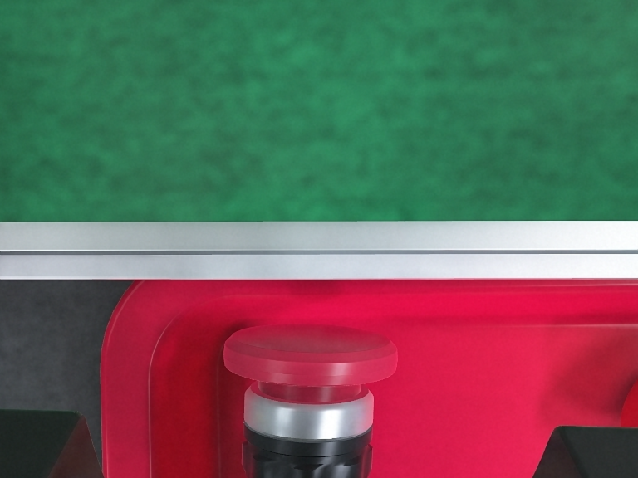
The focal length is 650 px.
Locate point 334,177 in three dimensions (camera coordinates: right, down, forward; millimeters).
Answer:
(3, -13, 133)

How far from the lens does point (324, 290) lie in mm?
169

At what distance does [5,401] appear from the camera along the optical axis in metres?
0.202

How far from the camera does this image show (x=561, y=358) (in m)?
0.196

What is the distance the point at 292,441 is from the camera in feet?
0.441

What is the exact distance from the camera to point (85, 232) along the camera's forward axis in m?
0.135

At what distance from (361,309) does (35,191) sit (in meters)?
0.092

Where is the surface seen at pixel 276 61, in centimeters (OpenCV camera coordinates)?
(-0.9, -3.6, 13.2)

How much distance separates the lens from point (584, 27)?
5.16 inches

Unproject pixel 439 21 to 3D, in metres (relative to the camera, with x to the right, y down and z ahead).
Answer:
(0.024, -0.044, 0.131)

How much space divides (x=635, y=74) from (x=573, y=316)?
0.085 meters

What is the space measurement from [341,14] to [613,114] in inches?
2.31

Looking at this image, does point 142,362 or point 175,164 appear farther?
point 142,362

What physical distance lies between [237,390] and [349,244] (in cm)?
8.2

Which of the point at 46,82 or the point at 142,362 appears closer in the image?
the point at 46,82

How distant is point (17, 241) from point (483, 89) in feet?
0.331

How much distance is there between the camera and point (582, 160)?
132 mm

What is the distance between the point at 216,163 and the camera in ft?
0.435

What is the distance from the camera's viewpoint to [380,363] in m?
0.135
